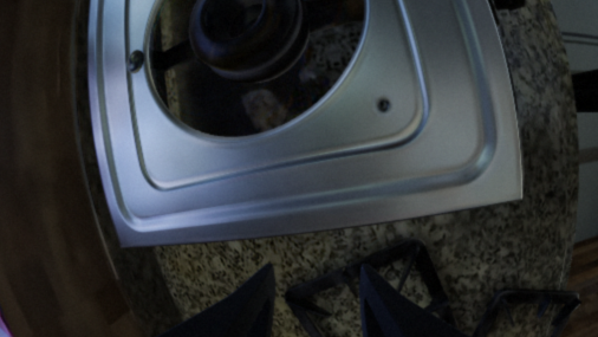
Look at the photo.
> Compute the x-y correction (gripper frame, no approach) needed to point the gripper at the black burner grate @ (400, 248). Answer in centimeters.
right: 8.5 cm, down: 8.6 cm
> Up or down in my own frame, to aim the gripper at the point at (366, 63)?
up
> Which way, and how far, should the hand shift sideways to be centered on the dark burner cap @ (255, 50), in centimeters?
left: 3.8 cm
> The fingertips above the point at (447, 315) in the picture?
yes
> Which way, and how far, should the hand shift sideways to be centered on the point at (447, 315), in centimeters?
right: 15.6 cm
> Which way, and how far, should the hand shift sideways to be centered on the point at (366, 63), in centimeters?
right: 2.6 cm
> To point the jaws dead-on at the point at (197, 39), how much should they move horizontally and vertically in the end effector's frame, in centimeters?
left: 7.9 cm, up: 10.9 cm
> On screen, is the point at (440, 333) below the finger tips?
yes
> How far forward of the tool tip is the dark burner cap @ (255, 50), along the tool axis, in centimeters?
7.7 cm
